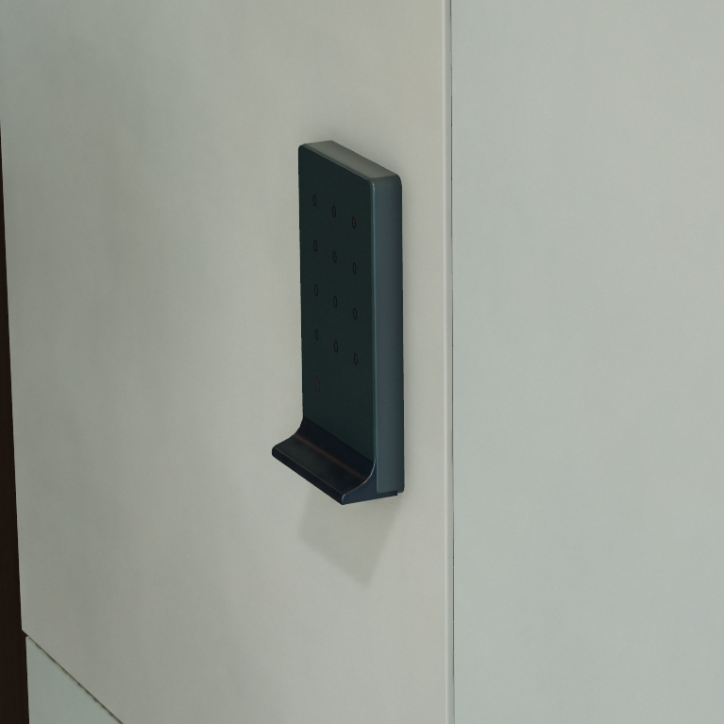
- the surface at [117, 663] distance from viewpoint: 1.4 metres
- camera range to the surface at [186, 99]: 1.3 metres
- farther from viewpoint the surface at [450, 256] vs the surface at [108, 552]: the surface at [108, 552]
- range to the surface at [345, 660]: 1.2 metres
